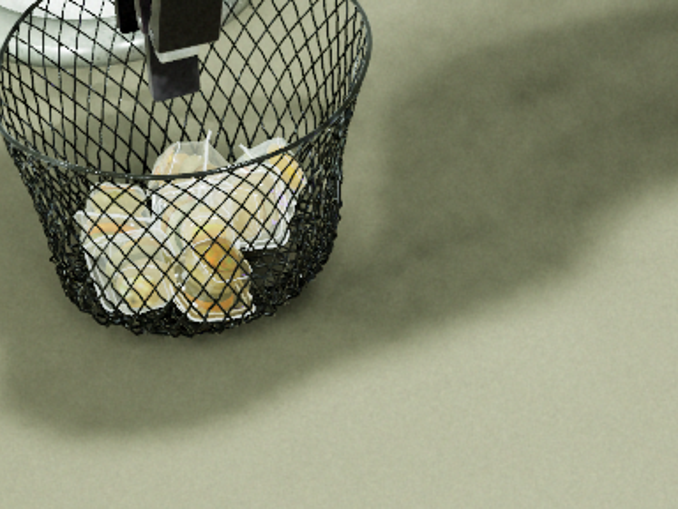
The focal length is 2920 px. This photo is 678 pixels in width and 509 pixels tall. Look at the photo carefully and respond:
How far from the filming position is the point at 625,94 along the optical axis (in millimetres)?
1473

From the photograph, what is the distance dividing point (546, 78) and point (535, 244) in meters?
0.151

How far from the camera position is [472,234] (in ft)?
4.524

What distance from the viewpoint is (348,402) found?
4.190ft

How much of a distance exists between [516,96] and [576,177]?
8.3 cm

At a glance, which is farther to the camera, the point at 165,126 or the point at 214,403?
the point at 165,126

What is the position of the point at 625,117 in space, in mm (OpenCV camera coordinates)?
(143, -68, 1455)

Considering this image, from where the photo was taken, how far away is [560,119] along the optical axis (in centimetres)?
145.8

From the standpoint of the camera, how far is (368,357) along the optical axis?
51.30 inches

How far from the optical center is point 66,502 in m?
1.233

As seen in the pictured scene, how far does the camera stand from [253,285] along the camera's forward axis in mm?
1356

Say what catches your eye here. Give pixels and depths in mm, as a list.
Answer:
- black basket (334, 159): 1318 mm

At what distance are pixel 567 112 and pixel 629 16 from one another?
0.100m

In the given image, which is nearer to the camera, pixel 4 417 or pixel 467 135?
pixel 4 417

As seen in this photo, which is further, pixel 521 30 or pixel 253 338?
pixel 521 30

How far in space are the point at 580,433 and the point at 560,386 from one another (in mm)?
35

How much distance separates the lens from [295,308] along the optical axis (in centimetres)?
133.9

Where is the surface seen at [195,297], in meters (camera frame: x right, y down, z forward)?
(-0.064, 0.019, 1.302)
